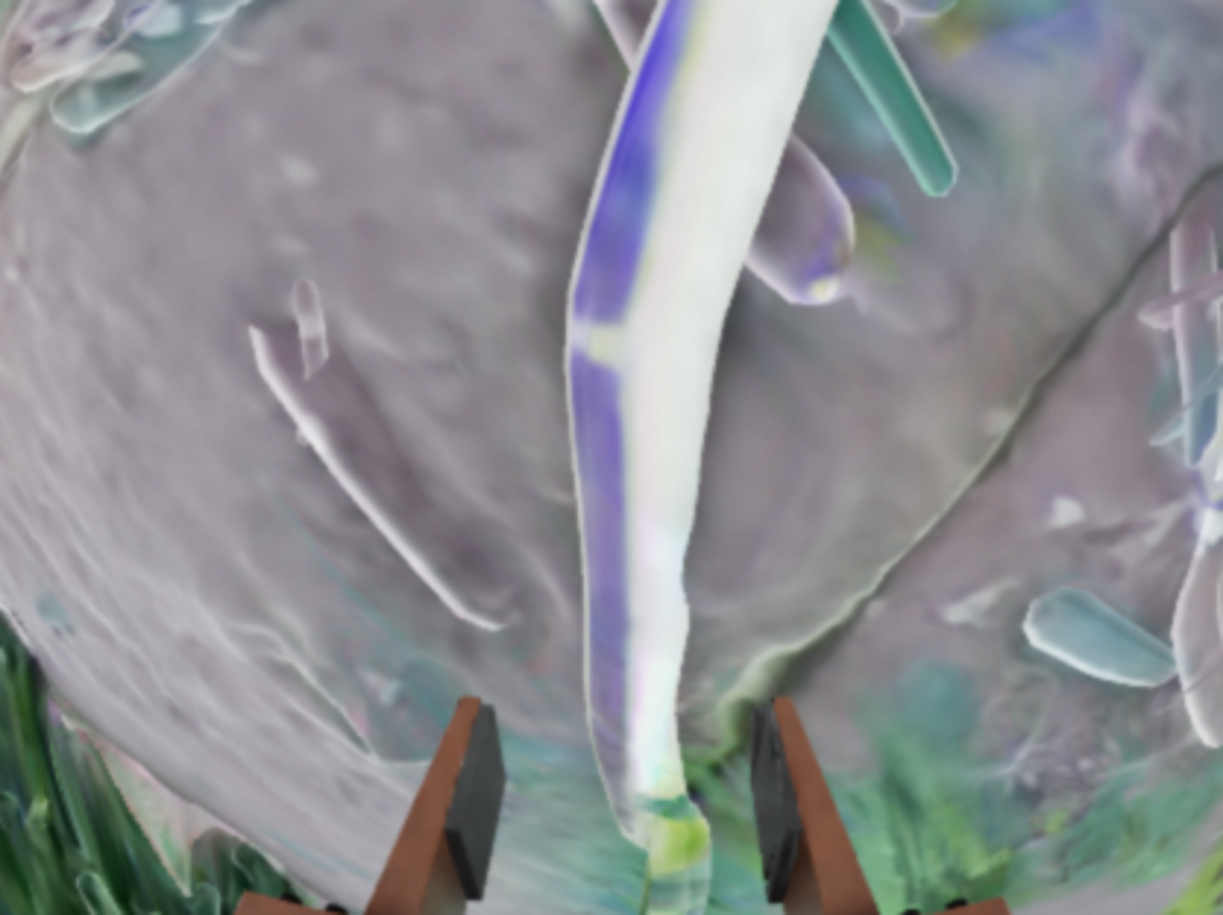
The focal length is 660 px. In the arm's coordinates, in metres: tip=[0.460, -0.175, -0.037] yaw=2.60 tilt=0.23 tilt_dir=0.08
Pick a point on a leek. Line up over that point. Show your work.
Leek: at (655, 294)
Spot straight below the gripper: (659, 617)
Offset right in the picture ≈ -0.002 m
Offset up in the picture ≈ 0.087 m
Picture right, in the arm's axes = (cos(yaw), sin(yaw)) = (cos(2.60), sin(2.60)) = (-0.857, 0.516)
Picture up, in the arm's axes = (-sin(yaw), cos(yaw)) = (-0.516, -0.857)
Move = offset right * picture right + offset up * picture up = -0.002 * (-0.857, 0.516) + 0.087 * (-0.516, -0.857) = (-0.043, -0.076) m
Target = tip + move = (0.460, -0.175) + (-0.043, -0.076) = (0.417, -0.251) m
Distance to move = sqrt((-0.043)^2 + (-0.076)^2) = 0.087 m
Lined up to begin with (within 0.02 m)? 0.087 >= 0.02, so no
